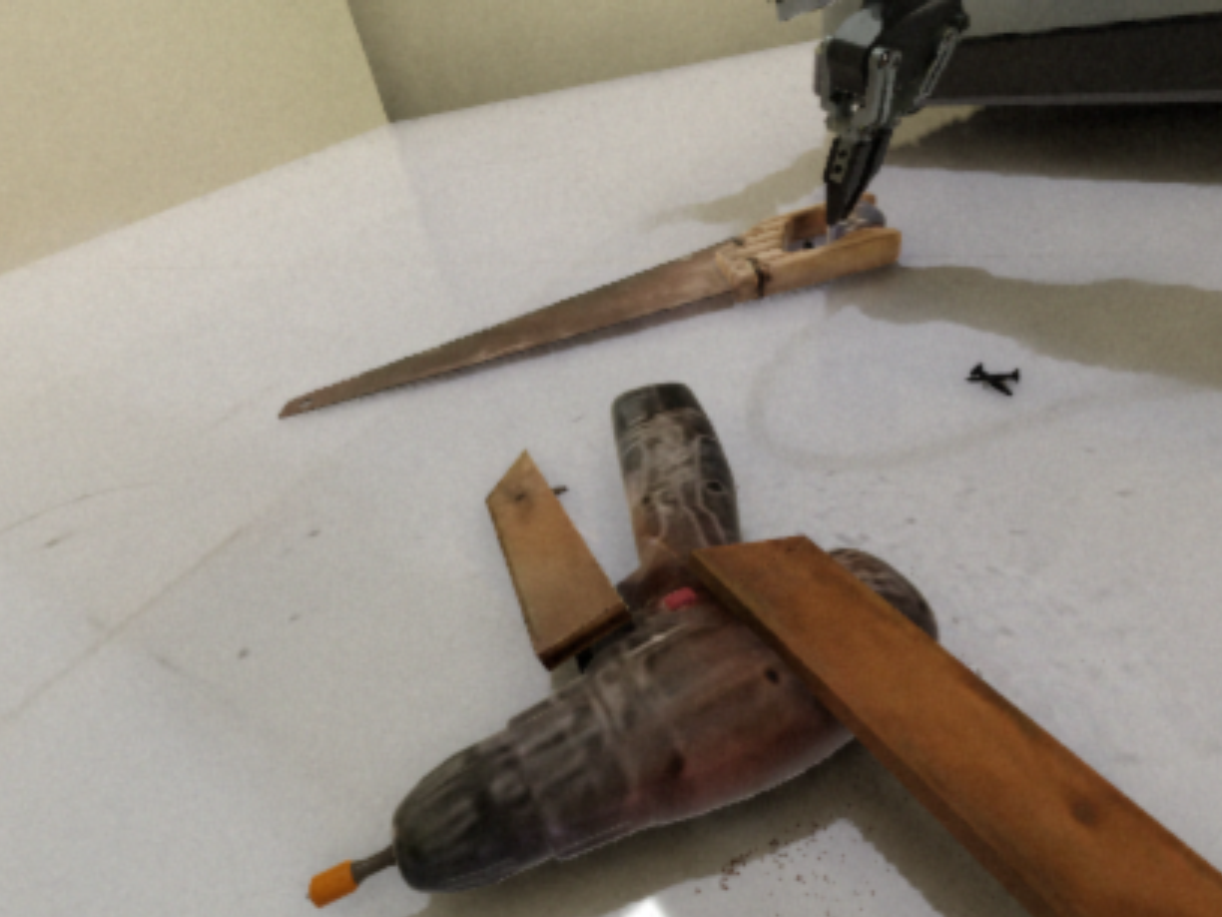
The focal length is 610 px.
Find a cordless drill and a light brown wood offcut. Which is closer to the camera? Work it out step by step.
Cordless drill: pixel (654, 696), depth ≈ 17.4 cm
Light brown wood offcut: pixel (549, 570), depth ≈ 23.7 cm
Depths: 17.4 < 23.7
Closer: cordless drill
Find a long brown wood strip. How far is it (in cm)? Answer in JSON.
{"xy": [971, 735], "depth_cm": 14.7}
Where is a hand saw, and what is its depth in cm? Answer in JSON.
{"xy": [756, 268], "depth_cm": 45.3}
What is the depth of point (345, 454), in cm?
42.4
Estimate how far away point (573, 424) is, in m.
0.388
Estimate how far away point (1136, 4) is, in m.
0.432
